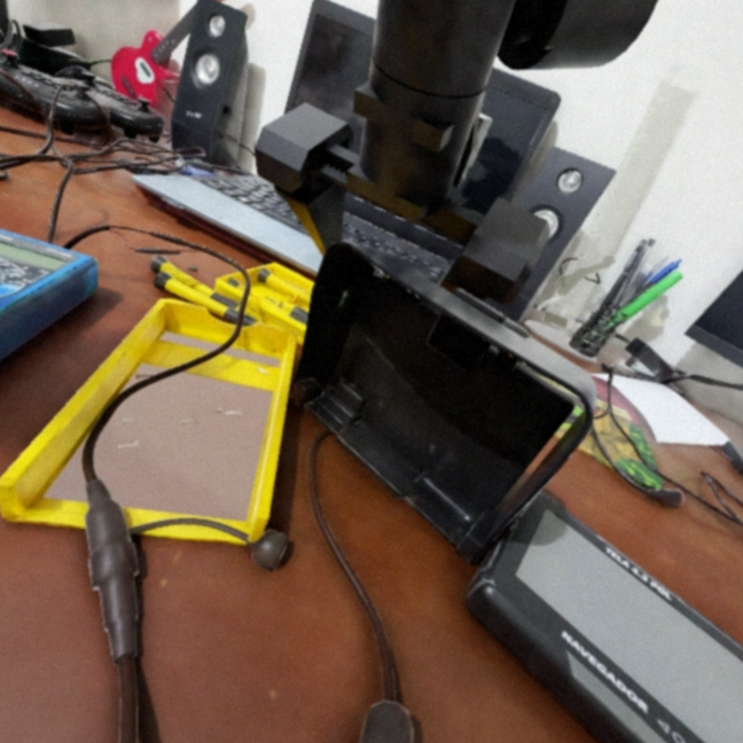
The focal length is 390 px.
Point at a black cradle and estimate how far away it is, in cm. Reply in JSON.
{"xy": [455, 466], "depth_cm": 20.1}
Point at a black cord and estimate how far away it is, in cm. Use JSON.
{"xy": [118, 608], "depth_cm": 11.6}
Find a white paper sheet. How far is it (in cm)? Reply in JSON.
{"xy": [668, 408], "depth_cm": 44.6}
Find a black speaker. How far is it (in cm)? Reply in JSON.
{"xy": [220, 34], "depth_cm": 53.1}
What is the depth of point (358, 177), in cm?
21.7
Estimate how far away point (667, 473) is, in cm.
33.4
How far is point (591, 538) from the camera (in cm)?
19.7
